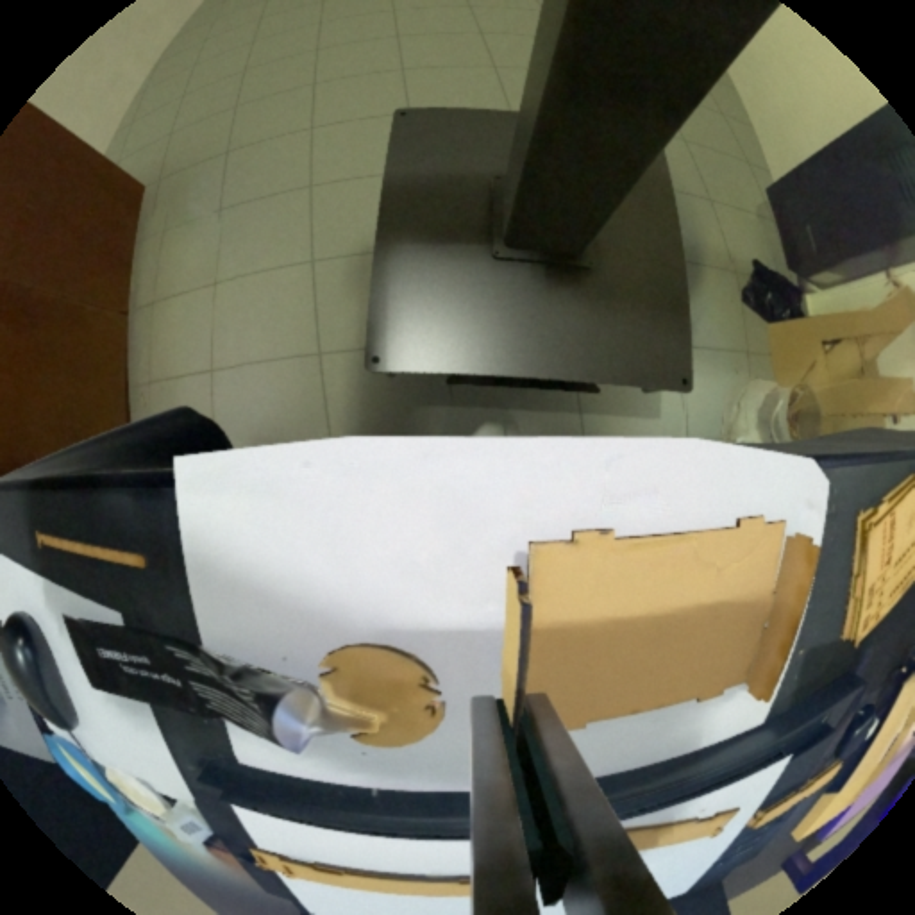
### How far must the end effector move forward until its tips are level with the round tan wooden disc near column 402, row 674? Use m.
about 0.045 meters

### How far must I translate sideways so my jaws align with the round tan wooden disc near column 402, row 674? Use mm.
left by 33 millimeters

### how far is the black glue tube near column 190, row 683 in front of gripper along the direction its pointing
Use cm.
about 4.7 centimeters

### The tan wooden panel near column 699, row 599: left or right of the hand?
right

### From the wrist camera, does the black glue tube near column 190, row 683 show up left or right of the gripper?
left

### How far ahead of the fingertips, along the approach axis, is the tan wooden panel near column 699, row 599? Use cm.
about 4.1 centimeters

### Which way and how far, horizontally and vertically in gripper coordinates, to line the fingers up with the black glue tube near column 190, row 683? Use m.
left by 0.136 meters, down by 0.028 meters

